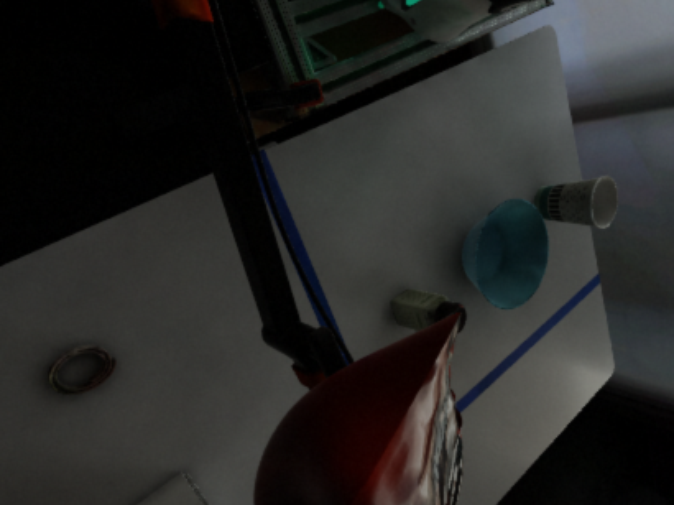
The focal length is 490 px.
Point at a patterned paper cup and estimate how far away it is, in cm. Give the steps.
Location: (597, 211)
Opposite edges: (576, 181), (576, 223)
Apparent size = 223 - 181 = 42 px
Actual size ≈ 7.0 cm
Depth = focal length × actual size / apparent size = 490 × 7.0 / 42 = 81.7 cm
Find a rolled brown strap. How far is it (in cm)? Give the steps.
Location: (104, 375)
Opposite edges: (71, 348), (91, 389)
Apparent size = √((91 - 71)² + (389 - 348)²) = 46 px
Actual size ≈ 4.6 cm
Depth = focal length × actual size / apparent size = 490 × 4.6 / 46 = 49.0 cm
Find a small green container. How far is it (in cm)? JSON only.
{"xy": [413, 310], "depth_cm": 67.7}
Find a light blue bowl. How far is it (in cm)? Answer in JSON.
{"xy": [497, 254], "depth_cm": 84.3}
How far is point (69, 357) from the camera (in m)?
0.480
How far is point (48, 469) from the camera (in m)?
0.492
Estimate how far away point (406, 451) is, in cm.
15.7
